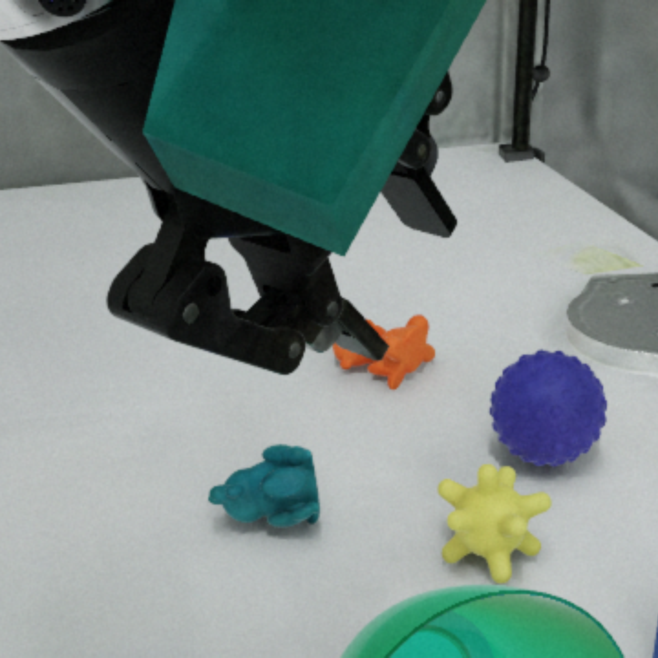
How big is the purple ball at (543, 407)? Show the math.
Physical size ≈ 8.4 cm
Opposite edges: (490, 407), (606, 407)
Apparent size = 606 - 490 = 116 px
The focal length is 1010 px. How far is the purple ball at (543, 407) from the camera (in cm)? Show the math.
Distance from the camera = focal length · physical size / apparent size = 1010 · 8.4 / 116 = 73.1 cm
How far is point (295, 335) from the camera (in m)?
0.31
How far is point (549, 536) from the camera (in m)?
0.69
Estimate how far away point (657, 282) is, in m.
1.00
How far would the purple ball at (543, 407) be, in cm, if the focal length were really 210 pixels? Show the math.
Distance from the camera = focal length · physical size / apparent size = 210 · 8.4 / 116 = 15.2 cm
